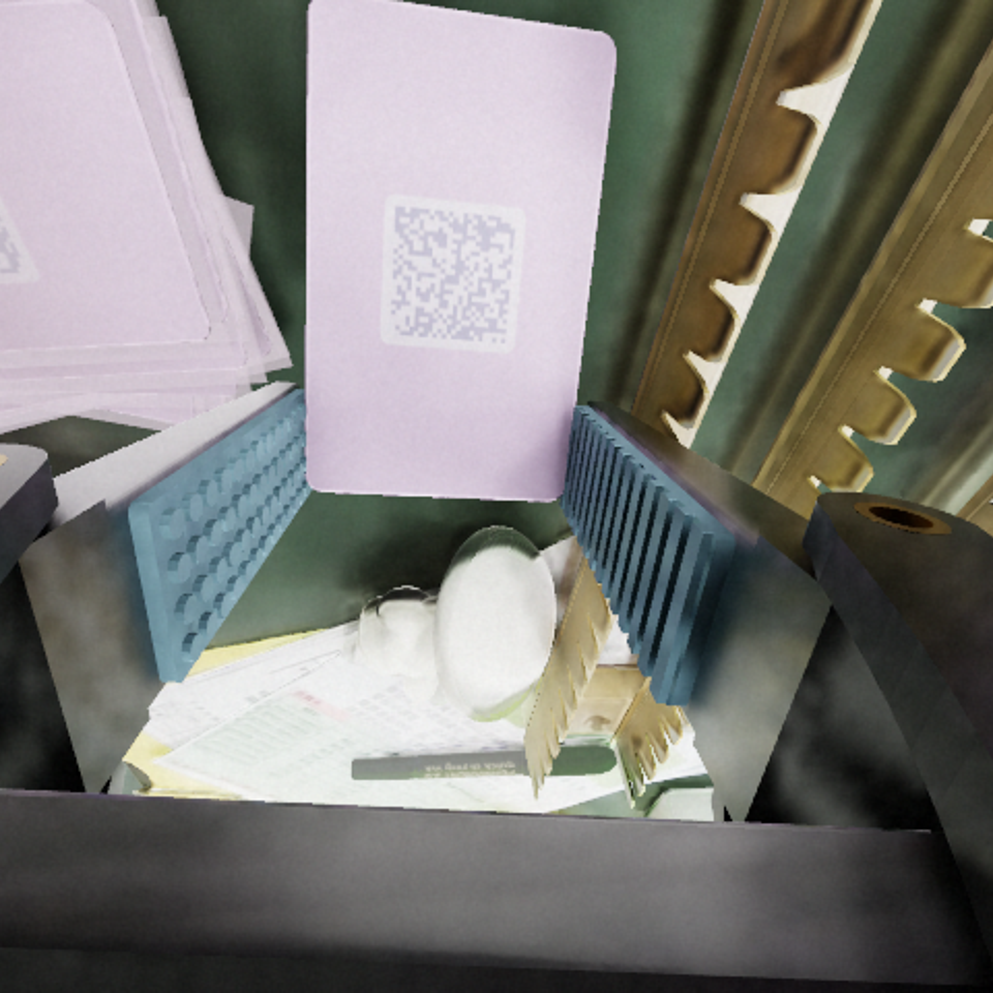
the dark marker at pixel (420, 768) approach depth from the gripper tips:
8.8 cm
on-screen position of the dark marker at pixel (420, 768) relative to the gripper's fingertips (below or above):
Below
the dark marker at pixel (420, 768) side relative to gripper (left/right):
Left
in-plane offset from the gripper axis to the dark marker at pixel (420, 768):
Left 1.3 cm, down 20.0 cm
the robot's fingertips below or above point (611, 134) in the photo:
Below
